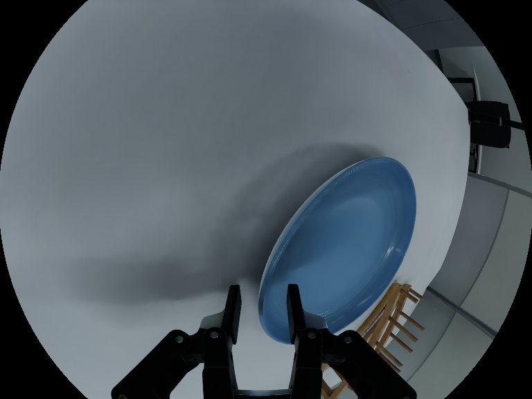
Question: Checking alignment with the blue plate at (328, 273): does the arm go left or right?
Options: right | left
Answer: right

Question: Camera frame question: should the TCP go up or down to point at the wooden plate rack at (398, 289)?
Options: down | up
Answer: down

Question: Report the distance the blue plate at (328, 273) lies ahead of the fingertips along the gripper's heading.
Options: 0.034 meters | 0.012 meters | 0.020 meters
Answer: 0.034 meters

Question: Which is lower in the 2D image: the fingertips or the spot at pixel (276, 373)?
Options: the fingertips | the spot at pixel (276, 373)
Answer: the spot at pixel (276, 373)

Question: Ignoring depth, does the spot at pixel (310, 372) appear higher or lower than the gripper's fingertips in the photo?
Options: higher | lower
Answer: lower

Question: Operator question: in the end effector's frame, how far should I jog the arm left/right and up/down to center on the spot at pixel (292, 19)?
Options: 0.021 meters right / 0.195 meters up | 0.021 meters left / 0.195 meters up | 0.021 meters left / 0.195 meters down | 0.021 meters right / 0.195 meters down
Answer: 0.021 meters right / 0.195 meters up

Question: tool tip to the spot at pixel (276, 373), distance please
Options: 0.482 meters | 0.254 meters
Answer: 0.254 meters

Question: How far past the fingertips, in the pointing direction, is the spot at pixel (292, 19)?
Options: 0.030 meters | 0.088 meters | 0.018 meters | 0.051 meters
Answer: 0.030 meters

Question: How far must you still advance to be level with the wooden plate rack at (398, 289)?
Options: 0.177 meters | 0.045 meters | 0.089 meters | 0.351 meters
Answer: 0.089 meters

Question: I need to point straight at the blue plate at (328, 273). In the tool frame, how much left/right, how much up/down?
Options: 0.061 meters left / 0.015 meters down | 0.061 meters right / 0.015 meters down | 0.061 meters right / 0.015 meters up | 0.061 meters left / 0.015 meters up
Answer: 0.061 meters right / 0.015 meters down

